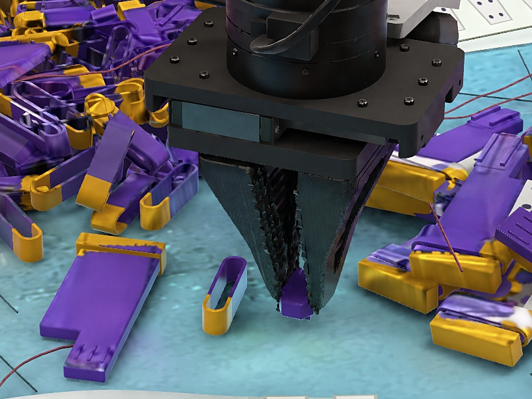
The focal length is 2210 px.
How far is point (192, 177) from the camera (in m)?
0.918
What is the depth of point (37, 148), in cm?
91.3
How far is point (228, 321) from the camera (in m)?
0.839
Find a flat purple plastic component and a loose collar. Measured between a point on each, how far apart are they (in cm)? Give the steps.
Flat purple plastic component: at (99, 268), depth ≈ 86.1 cm
Loose collar: at (163, 197), depth ≈ 91.6 cm
Gap in the image plane ≈ 3.5 cm
Depth gap = 91.6 − 86.1 = 5.5 cm
Total distance = √(gap in the image plane² + depth gap²) = √(3.5² + 5.5²) = 6.5 cm
